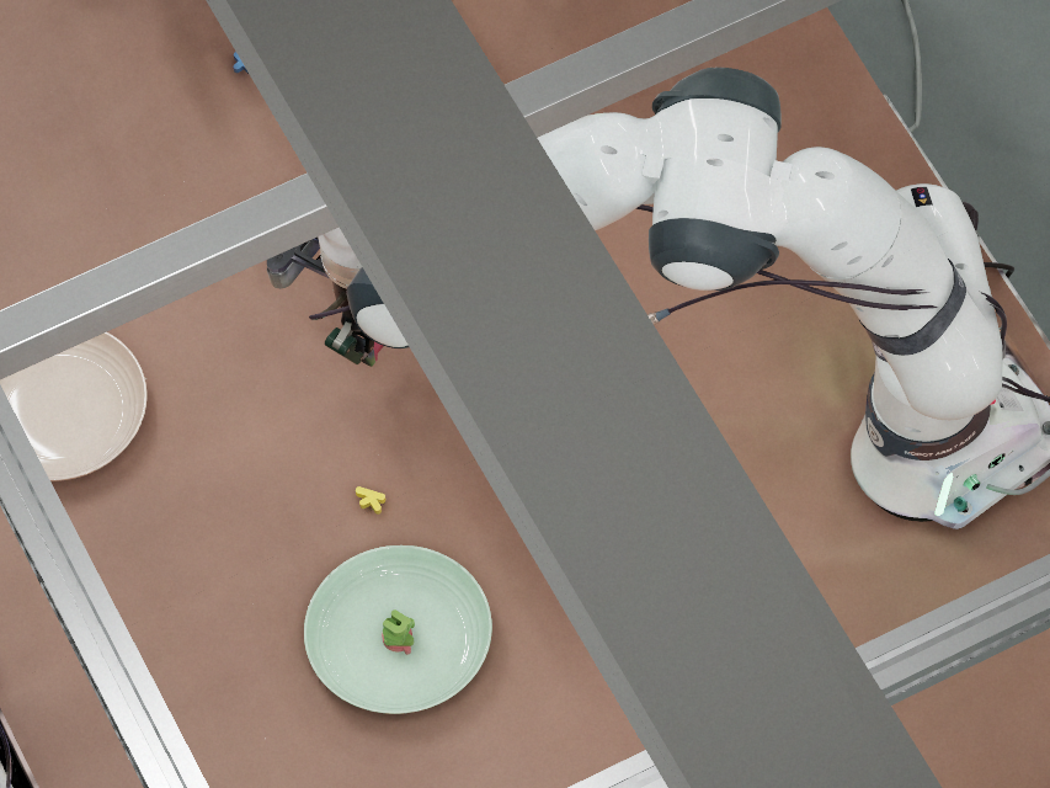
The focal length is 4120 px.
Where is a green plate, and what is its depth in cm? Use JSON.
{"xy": [329, 647], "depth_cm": 437.6}
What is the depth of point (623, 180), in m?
3.909
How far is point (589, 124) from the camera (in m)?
3.926
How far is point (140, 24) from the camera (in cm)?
477.3
